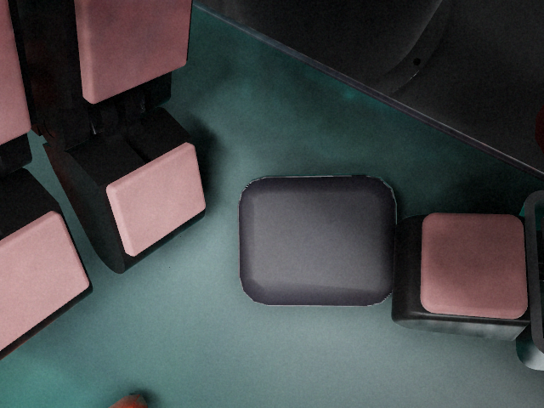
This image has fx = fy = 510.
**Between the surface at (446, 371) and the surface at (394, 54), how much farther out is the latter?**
The gap is 0.252 m.

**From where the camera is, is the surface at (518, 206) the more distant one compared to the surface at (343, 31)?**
nope

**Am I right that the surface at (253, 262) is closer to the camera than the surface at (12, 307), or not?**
nope

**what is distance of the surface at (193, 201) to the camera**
I'd estimate 0.124 m.

